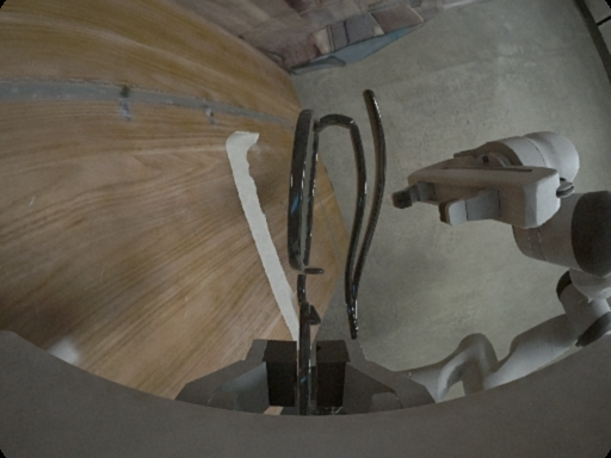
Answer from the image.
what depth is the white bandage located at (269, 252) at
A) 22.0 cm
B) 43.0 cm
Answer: B) 43.0 cm
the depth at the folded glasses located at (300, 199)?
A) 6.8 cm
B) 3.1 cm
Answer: A) 6.8 cm
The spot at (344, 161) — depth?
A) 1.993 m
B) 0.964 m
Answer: B) 0.964 m
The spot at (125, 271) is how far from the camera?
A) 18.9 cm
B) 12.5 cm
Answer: A) 18.9 cm
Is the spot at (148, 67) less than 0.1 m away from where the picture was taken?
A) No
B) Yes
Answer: A) No
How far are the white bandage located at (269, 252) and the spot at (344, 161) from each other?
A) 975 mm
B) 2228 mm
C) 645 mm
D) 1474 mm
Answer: C) 645 mm
